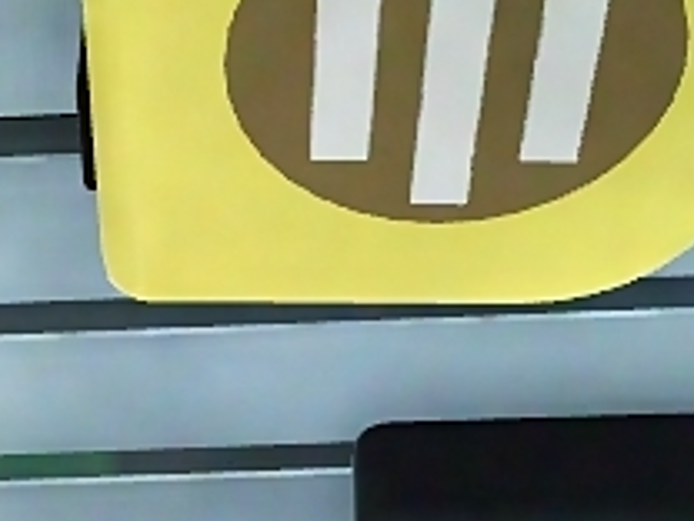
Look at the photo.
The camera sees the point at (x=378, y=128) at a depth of 14.1 cm.
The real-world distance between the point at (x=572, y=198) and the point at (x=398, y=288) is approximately 1.8 cm.
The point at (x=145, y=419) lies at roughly 22.6 cm from the camera.
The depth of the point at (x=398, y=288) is 15.6 cm.
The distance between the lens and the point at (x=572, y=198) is 14.8 cm.
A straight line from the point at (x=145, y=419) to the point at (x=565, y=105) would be 10.1 cm long.
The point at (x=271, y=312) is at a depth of 21.4 cm.
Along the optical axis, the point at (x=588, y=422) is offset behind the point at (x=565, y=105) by 8.7 cm.
